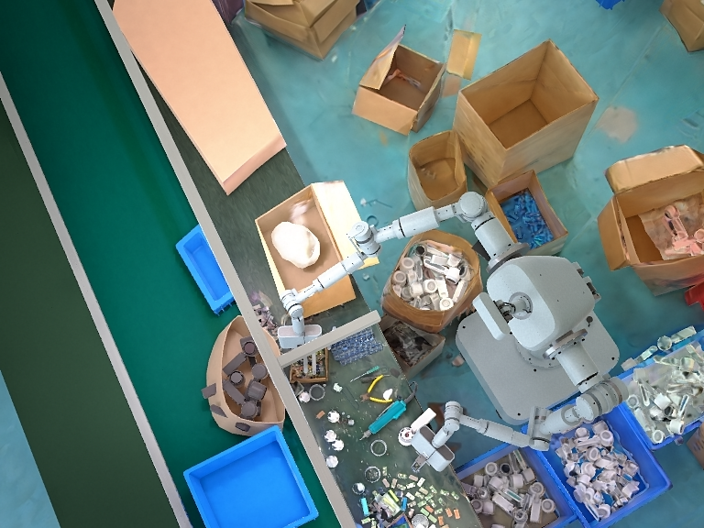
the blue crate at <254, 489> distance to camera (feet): 12.4
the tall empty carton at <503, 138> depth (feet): 16.3
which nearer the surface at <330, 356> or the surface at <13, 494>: surface at <330, 356>
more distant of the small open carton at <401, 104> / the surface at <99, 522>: small open carton at <401, 104>
